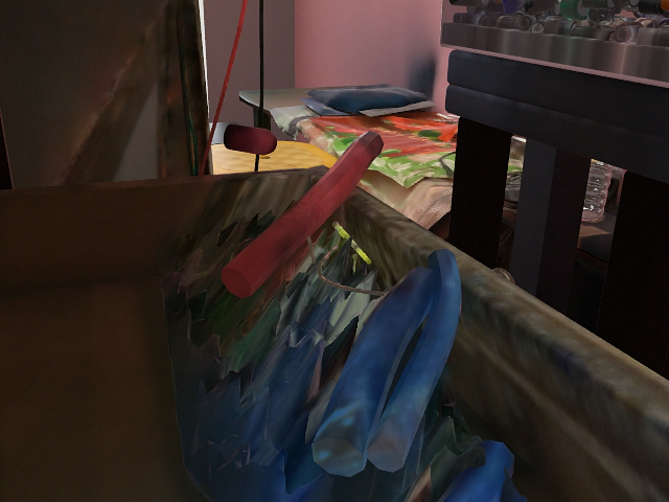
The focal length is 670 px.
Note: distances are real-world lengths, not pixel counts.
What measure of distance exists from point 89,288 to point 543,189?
2.083 feet

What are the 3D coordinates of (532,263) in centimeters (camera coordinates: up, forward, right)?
(-1.5, 85.0, 25.1)

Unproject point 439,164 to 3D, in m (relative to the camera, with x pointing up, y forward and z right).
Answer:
(0.150, 1.164, 0.182)

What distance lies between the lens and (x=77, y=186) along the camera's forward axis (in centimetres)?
29.5

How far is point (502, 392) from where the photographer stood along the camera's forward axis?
191 millimetres

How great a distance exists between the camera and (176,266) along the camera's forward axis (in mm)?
288

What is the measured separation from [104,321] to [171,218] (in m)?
0.060

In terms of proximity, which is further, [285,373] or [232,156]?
[232,156]

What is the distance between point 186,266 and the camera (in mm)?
280

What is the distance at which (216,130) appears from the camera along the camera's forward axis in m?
2.010

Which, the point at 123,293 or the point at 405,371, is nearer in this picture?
the point at 405,371

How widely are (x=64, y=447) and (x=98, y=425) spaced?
12mm

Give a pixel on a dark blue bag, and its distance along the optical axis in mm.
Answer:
(361,98), 1663 mm

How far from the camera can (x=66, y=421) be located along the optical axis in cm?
20.4

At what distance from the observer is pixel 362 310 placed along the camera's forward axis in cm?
21.4

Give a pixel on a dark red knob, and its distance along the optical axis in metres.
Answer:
[243,139], 0.315 metres

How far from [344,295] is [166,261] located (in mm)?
95

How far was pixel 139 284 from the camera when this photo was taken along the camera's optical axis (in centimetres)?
30.4
